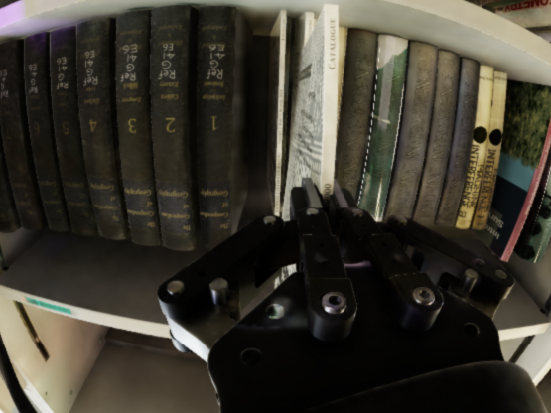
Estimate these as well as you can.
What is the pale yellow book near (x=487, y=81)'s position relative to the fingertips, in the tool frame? 28.1 cm to the right, 7.0 cm up, 21.2 cm forward
